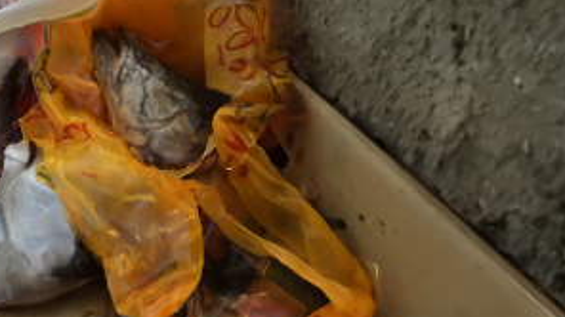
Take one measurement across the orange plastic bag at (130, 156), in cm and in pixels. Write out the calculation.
Actual size ≈ 13.0 cm
Edges: (49, 187), (280, 100)
Size in pixels = √((280 − 49)² + (187 − 100)²) = 247 px
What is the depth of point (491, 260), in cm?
24.2
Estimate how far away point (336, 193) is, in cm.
31.5
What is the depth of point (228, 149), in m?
0.31
